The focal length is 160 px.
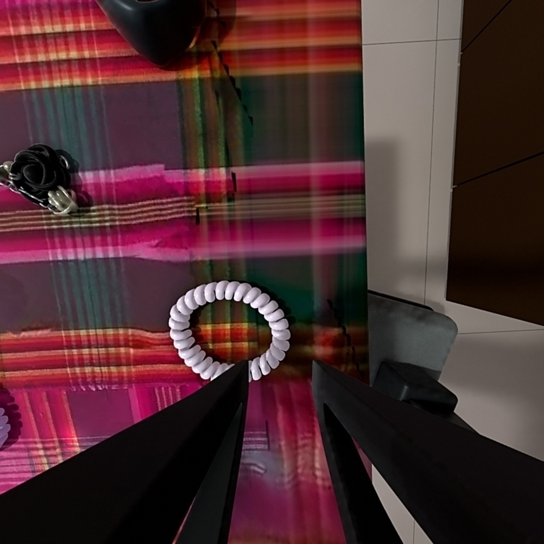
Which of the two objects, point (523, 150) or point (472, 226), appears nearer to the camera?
point (523, 150)

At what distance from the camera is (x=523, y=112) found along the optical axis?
1.259 feet

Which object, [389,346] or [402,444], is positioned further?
[389,346]

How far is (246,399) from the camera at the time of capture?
2.40 inches

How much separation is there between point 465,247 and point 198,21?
2.563ft

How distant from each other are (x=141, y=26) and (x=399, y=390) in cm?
57.4

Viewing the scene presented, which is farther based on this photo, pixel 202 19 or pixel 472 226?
pixel 472 226

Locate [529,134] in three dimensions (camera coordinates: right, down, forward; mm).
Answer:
(598, -320, 377)

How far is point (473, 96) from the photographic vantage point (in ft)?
1.553

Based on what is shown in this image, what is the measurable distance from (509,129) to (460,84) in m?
0.245

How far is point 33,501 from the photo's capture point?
14 mm

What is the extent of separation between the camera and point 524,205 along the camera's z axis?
0.390m

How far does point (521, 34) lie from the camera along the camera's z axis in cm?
38.0

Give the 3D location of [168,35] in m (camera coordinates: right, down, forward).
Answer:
(-0.041, -0.094, 0.064)

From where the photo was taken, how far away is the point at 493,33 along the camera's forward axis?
0.427 metres

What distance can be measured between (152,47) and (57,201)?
0.076 meters

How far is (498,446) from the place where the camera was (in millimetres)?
21
